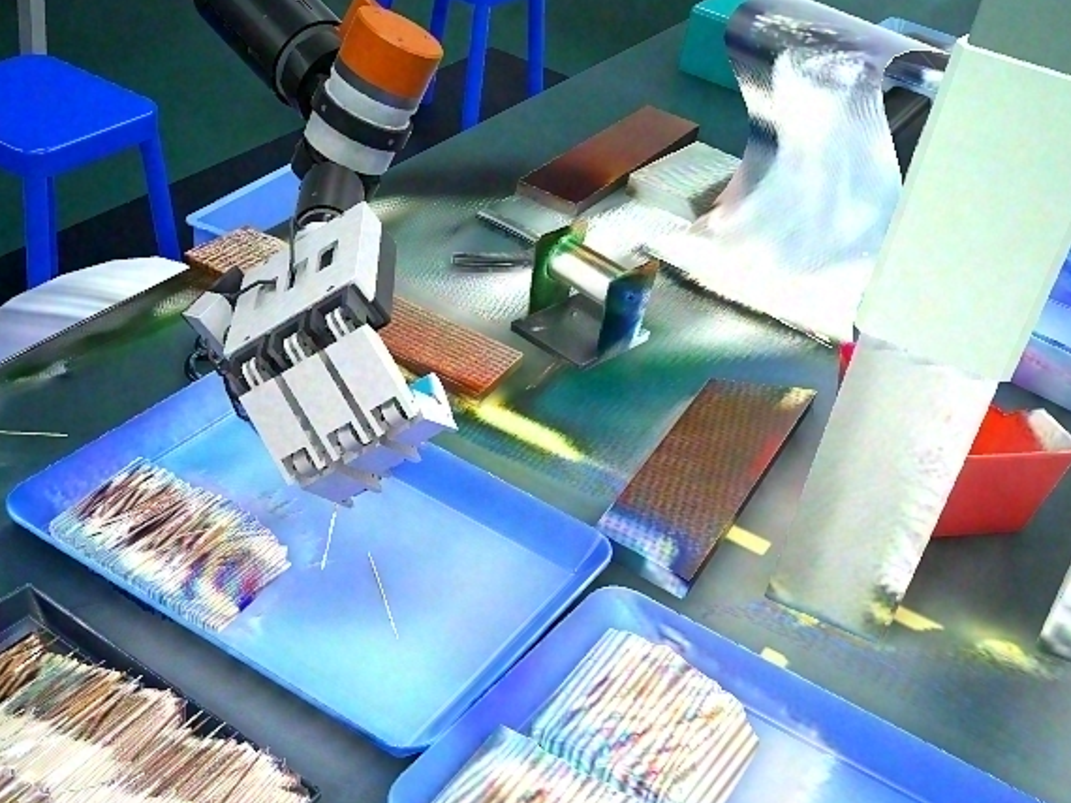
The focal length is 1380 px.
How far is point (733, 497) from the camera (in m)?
1.096
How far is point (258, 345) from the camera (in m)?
0.829
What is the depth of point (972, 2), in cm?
243.1
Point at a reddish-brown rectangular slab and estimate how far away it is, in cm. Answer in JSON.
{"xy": [686, 516], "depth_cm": 106.5}
